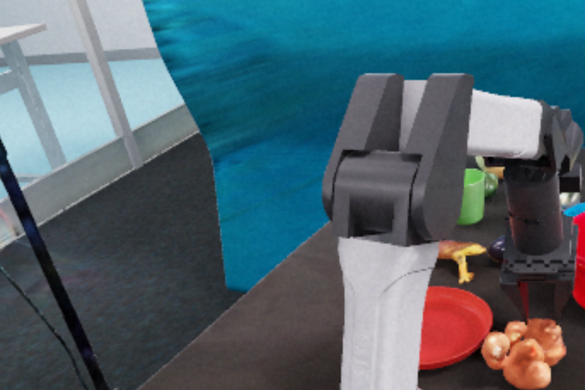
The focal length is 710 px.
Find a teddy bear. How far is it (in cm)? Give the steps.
Position in the image: (544, 351)
Edges: (486, 361), (566, 349)
Size in the image = sqrt((566 - 486)**2 + (361 - 349)**2) = 81 px
True size ~ 9.5 cm
Distance = focal length * true size / size in the image = 710 * 9.5 / 81 = 83.3 cm
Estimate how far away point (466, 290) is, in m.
1.074
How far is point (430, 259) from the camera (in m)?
0.543
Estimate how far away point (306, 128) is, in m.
1.804
